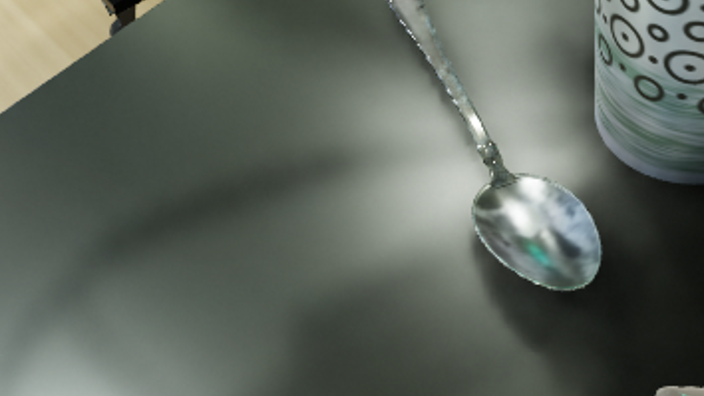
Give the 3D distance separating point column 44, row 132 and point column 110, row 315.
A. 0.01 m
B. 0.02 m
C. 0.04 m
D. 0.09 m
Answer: D. 0.09 m
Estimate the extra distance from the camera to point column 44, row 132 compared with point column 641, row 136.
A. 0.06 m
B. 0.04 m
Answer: A. 0.06 m
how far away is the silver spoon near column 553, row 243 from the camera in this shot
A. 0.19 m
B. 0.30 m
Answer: B. 0.30 m
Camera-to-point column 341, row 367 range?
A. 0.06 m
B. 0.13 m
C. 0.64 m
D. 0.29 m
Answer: D. 0.29 m
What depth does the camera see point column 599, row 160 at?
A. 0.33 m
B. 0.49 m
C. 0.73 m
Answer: A. 0.33 m
